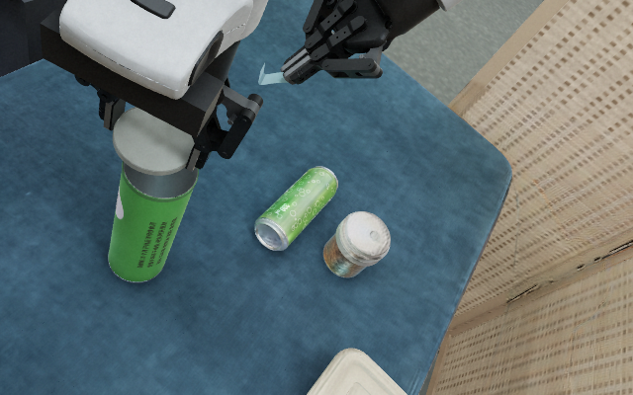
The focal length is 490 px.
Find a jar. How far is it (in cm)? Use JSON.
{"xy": [331, 248], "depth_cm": 68.4}
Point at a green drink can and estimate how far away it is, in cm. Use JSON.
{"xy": [304, 209], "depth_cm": 67.2}
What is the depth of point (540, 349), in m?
1.11
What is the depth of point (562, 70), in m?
0.92
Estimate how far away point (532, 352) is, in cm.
112.6
